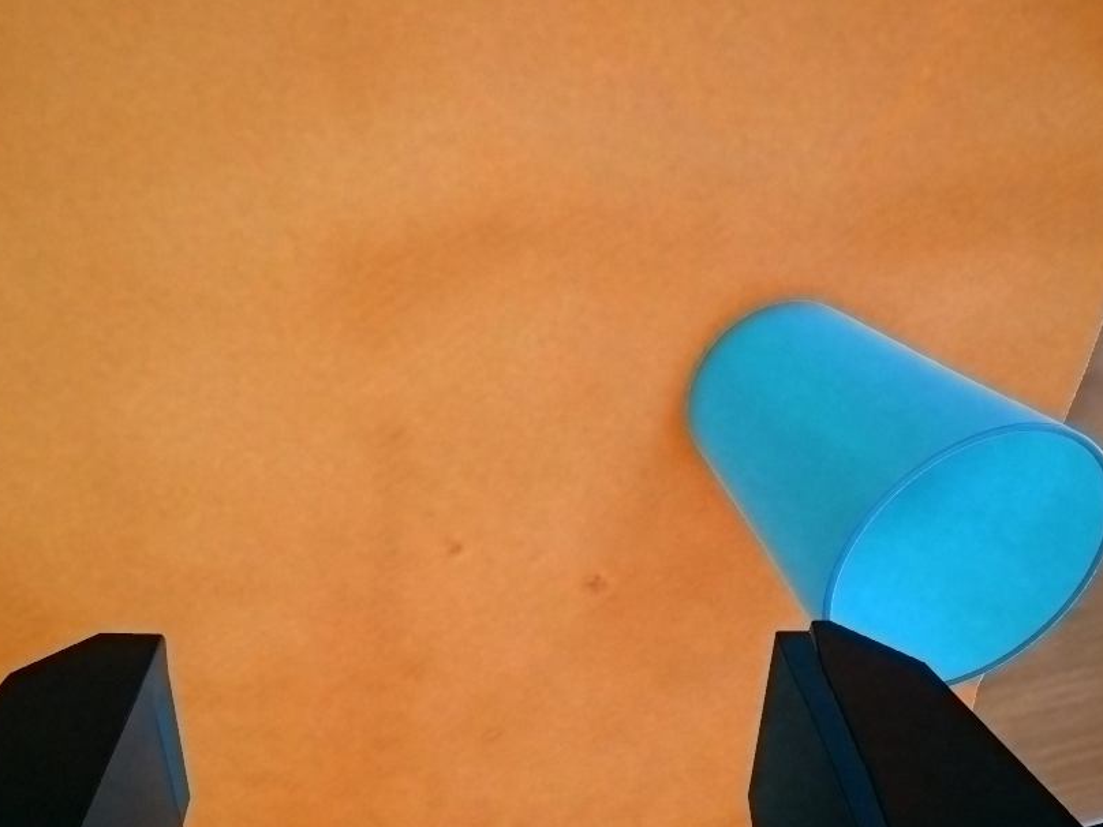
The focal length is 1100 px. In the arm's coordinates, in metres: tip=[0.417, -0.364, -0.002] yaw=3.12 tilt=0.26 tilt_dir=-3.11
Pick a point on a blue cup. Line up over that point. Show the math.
Blue cup: pixel (943, 534)
Spot straight below the gripper: (334, 345)
Gap right in the picture ≈ 0.087 m
Gap up in the picture ≈ -0.027 m
Picture right, in the arm's axes = (cos(yaw), sin(yaw)) = (cos(3.12), sin(3.12)) = (-1.000, 0.022)
Picture up, in the arm's axes = (-sin(yaw), cos(yaw)) = (-0.022, -1.000)
Move = gap right × picture right + gap up × picture up = 0.087 × (-1.000, 0.022) + (-0.027) × (-0.022, -1.000) = (-0.086, 0.029) m
Target = tip + move = (0.417, -0.364) + (-0.086, 0.029) = (0.331, -0.335) m
Distance to move = √((-0.086)² + 0.029²) = 0.091 m
Lined up before moving (within 0.02 m)? 0.091 ≥ 0.02, so no
